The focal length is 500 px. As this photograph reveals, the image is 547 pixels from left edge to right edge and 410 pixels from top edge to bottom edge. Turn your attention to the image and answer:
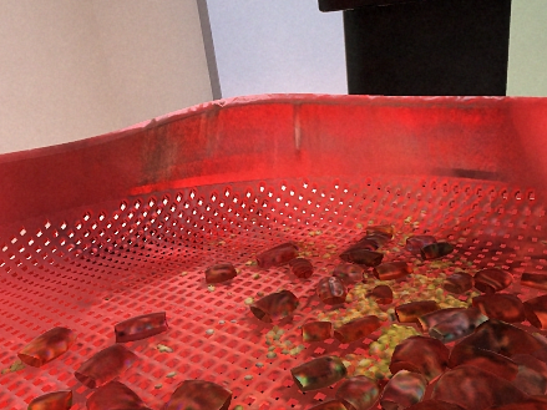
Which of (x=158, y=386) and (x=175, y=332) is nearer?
(x=158, y=386)

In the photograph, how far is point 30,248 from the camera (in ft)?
0.934

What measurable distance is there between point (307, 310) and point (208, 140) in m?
0.145

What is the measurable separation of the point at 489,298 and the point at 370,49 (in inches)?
13.42

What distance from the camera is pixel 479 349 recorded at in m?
0.146

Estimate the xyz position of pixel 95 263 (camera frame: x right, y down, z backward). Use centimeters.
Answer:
(-9.7, 3.2, -27.2)

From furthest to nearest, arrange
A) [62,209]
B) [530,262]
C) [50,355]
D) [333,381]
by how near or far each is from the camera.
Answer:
[62,209] → [530,262] → [50,355] → [333,381]

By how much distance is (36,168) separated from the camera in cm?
29.1

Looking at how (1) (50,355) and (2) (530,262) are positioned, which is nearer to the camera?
(1) (50,355)

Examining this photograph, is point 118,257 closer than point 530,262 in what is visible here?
No

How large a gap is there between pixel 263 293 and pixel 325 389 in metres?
0.063

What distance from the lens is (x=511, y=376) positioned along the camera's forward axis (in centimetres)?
13.5

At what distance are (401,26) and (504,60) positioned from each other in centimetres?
9.9

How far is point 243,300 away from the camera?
20.5cm

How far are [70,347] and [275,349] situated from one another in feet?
0.258

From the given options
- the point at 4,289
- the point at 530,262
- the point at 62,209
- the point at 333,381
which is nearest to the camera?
the point at 333,381

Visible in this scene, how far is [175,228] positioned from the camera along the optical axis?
0.295 meters

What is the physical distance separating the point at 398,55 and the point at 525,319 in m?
0.343

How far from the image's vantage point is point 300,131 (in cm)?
29.1

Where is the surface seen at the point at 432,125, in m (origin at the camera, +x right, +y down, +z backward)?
(0.084, -0.042, -0.260)

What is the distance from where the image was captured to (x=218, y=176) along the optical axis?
1.004 feet

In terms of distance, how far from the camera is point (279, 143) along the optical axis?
29.6 centimetres

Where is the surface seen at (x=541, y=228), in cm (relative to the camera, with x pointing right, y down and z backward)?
(12.2, 1.1, -22.4)
